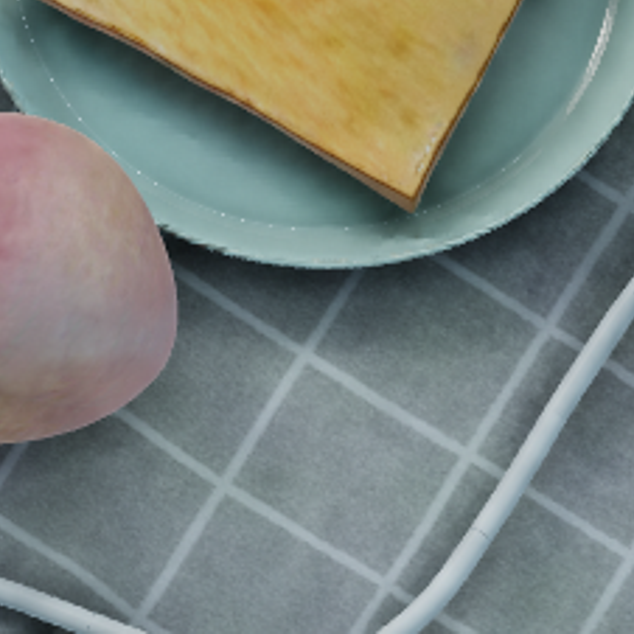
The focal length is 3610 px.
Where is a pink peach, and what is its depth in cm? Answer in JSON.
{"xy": [29, 318], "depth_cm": 83.1}
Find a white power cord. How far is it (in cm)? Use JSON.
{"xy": [542, 439], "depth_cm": 89.2}
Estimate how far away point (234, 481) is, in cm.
89.8
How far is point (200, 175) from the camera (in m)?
0.91
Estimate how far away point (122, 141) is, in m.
0.92
